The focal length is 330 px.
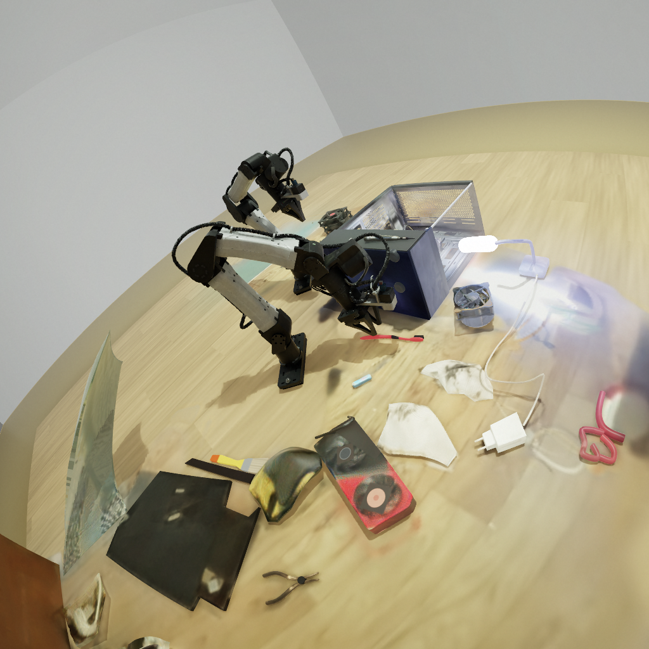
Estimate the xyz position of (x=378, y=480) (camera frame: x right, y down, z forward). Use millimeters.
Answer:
(96, 276, 532)

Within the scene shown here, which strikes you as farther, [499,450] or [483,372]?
[483,372]

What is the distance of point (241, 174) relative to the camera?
3.223 ft

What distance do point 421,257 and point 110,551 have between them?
3.843ft

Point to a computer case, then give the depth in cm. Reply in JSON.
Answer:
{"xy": [412, 263], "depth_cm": 72.9}

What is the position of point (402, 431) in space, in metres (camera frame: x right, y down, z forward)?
(0.151, 0.210, 0.604)

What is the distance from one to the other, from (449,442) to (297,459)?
11.76 inches

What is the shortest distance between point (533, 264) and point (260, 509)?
0.913m

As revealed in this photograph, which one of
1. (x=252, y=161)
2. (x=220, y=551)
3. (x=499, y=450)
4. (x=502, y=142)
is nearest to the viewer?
(x=499, y=450)

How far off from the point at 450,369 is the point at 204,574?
2.283 ft

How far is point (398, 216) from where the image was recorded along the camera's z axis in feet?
3.827

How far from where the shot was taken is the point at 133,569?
0.568 meters

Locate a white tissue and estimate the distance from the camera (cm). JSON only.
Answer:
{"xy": [406, 433], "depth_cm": 59.7}

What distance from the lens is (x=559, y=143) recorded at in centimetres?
134.6

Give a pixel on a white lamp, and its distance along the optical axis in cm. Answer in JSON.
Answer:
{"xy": [526, 268], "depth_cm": 76.3}

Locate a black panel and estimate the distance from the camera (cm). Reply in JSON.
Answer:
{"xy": [172, 526], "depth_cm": 64.4}

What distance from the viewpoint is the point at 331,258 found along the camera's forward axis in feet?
2.408

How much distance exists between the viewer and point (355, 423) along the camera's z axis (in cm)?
65.0

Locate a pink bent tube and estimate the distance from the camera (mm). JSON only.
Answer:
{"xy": [605, 431], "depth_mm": 399}

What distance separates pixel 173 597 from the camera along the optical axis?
485 mm

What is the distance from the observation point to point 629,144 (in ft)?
3.413

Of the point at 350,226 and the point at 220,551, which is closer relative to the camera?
the point at 220,551
